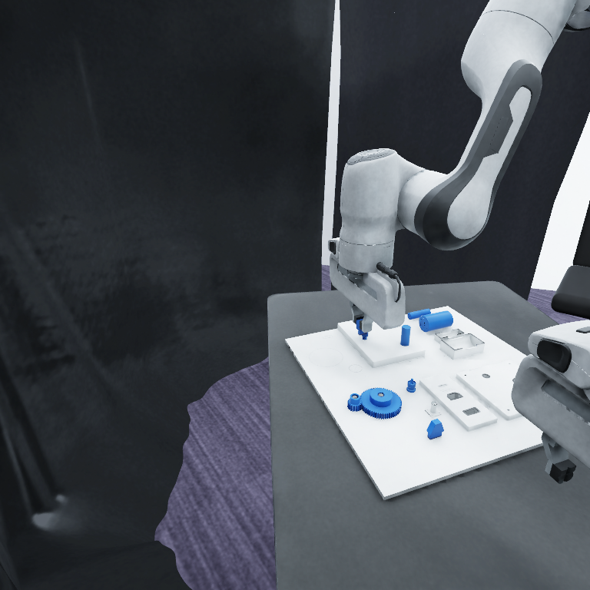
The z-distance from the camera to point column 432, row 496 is 480 millimeters.
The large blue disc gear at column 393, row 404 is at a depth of 604 millimeters.
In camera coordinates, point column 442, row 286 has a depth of 1031 millimeters.
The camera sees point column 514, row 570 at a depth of 401 millimeters.
